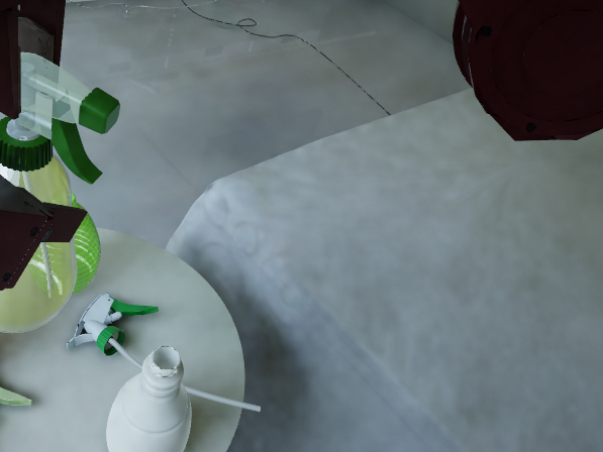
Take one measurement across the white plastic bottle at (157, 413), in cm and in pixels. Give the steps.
Actual size ≈ 7.3 cm
Edge pixels: (115, 399), (190, 424)
Size in the image = sqrt((190 - 115)^2 + (424 - 399)^2) = 79 px
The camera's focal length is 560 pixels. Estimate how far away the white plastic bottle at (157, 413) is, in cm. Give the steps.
Distance = focal length * actual size / size in the image = 560 * 7.3 / 79 = 51.7 cm
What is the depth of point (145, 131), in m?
1.638
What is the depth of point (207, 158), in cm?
161.1
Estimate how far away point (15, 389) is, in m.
0.580
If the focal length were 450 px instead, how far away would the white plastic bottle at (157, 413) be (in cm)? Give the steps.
Distance = focal length * actual size / size in the image = 450 * 7.3 / 79 = 41.6 cm
